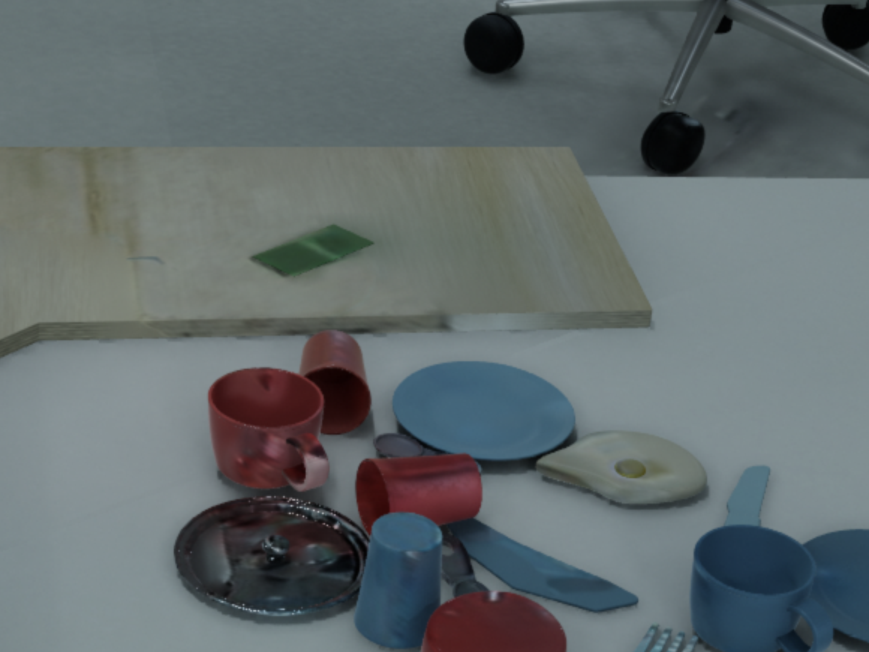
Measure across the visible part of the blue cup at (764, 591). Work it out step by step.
Real span ≈ 5.6 cm
Edge pixels: (691, 585), (808, 596)
Span in the image = √((808 - 691)² + (596 - 585)²) = 118 px
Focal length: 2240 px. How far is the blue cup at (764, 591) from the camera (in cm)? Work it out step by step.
Distance = focal length × real span / span in the image = 2240 × 5.6 / 118 = 106.3 cm
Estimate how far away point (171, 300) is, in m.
1.26
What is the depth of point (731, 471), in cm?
120.7
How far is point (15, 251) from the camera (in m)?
1.29
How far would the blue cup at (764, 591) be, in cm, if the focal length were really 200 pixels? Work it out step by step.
Distance = focal length × real span / span in the image = 200 × 5.6 / 118 = 9.5 cm
